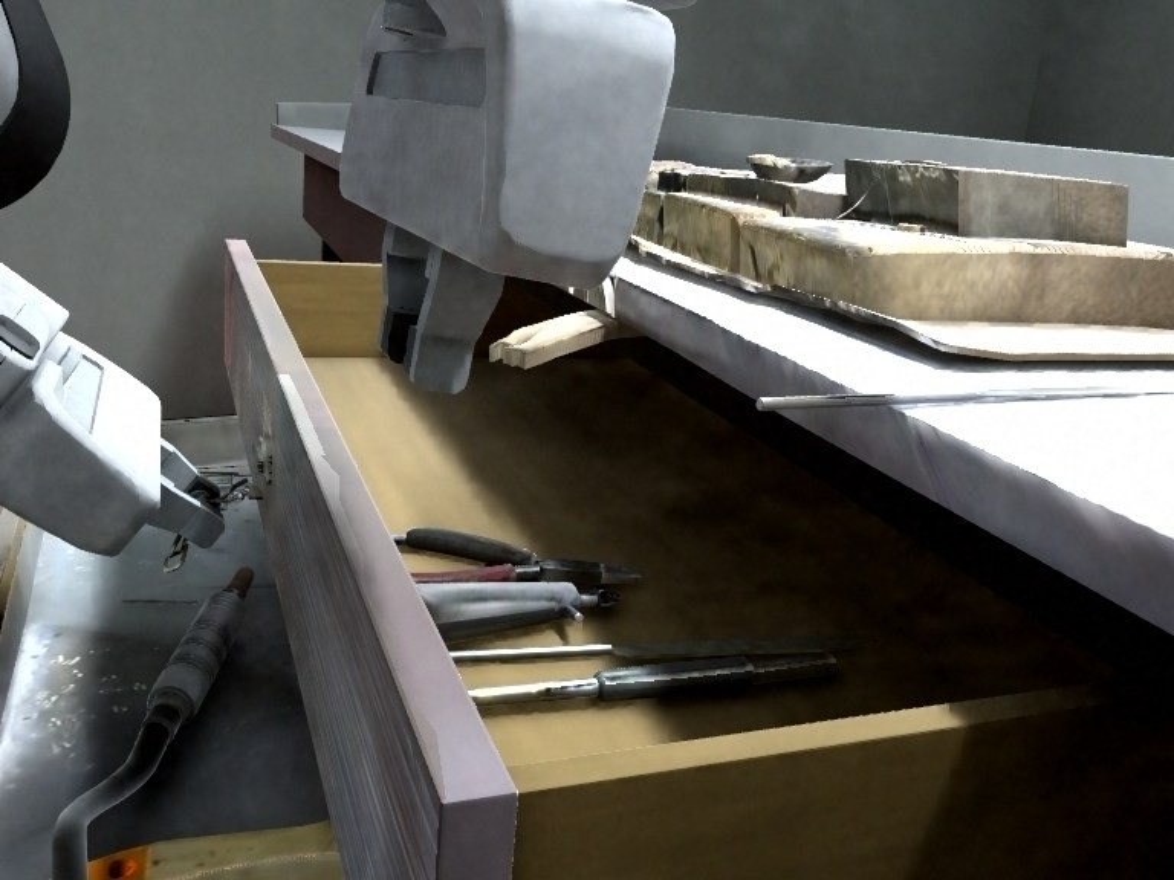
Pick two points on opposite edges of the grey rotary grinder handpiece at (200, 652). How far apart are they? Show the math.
Physical size ≈ 2.5 cm
Edges: (180, 642), (221, 663)
Apparent size = √((221 − 180)² + (663 − 642)²) = 46 px
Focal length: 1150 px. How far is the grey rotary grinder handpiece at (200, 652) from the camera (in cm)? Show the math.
Distance from the camera = focal length × physical size ÷ apparent size = 1150 × 2.5 ÷ 46 = 62.5 cm
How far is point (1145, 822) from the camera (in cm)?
36.8
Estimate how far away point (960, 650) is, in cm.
56.5
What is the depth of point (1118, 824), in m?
0.36
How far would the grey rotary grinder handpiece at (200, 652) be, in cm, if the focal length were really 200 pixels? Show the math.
Distance from the camera = focal length × physical size ÷ apparent size = 200 × 2.5 ÷ 46 = 10.9 cm
